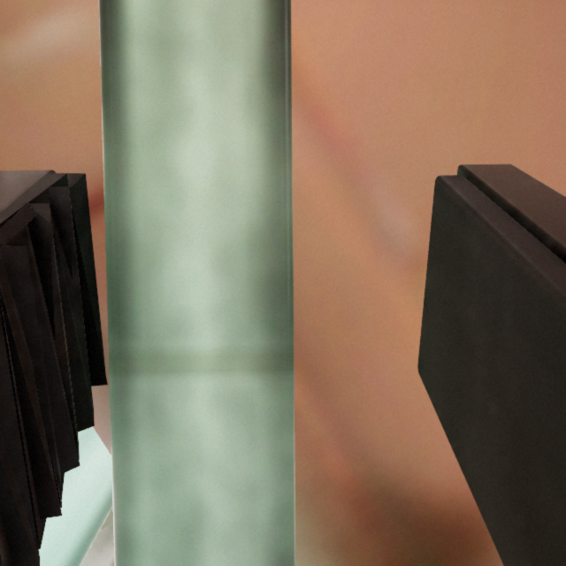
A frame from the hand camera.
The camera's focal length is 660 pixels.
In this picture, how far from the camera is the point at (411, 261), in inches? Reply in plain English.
Seen from the camera, the point at (411, 261) lies at a depth of 4.9 in.
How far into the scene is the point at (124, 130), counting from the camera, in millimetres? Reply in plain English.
Looking through the camera, the point at (124, 130) is about 68 mm away.
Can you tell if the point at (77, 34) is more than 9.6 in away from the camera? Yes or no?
No.
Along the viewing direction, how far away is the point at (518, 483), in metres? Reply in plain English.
Seen from the camera, the point at (518, 483) lies at a depth of 0.054 m.
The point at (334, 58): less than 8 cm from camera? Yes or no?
No.
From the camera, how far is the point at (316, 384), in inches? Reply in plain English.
Along the camera's viewing axis, the point at (316, 384) is 4.9 in out.
